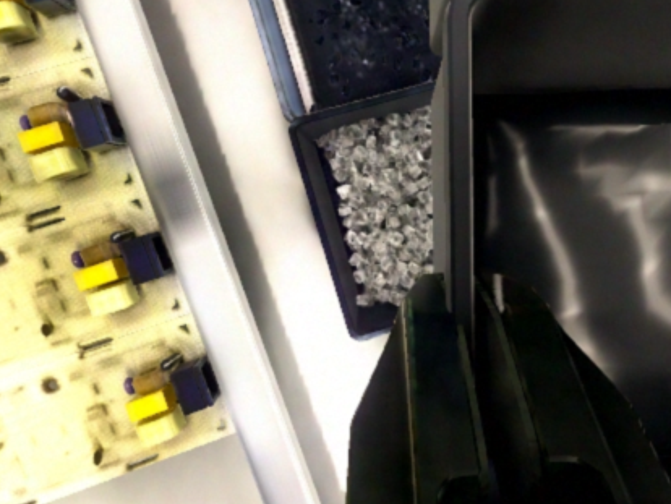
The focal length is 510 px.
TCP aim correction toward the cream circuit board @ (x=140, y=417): left by 13 centimetres / down by 13 centimetres
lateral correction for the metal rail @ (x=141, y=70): left
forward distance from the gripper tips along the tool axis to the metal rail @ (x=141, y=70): 16 centimetres
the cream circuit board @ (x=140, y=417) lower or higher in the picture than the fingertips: lower
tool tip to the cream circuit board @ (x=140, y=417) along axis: 8 centimetres
